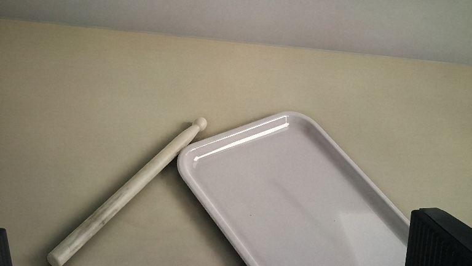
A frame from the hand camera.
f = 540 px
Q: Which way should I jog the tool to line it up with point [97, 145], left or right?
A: left
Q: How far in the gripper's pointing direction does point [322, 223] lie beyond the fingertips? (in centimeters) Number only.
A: 36
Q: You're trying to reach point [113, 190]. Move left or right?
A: left
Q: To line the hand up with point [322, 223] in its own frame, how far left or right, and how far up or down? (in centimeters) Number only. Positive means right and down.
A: +12, +22
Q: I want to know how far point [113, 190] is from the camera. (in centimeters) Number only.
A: 50
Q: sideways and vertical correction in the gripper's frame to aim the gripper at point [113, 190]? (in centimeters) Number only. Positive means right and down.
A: -9, +17
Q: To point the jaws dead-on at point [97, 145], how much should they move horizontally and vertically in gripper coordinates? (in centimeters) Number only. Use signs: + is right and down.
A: -11, +14
